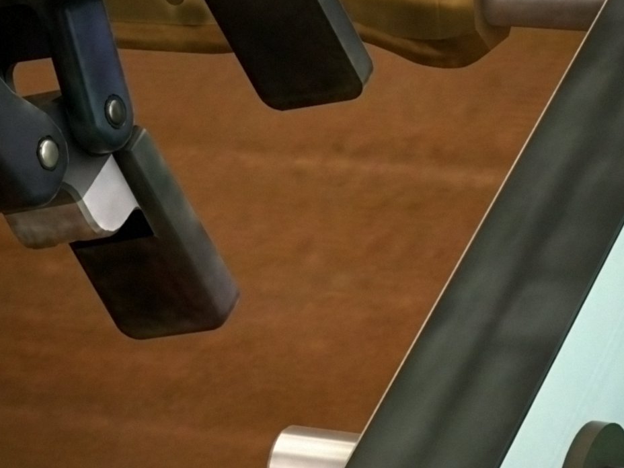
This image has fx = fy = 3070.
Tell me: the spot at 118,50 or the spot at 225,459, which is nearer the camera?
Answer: spot at 225,459
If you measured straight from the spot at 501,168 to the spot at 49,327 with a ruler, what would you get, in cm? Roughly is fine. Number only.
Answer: 31
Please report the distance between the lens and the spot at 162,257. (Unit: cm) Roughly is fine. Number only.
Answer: 49
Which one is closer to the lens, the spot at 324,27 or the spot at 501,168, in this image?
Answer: spot at 324,27
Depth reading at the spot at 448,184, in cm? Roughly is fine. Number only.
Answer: 199
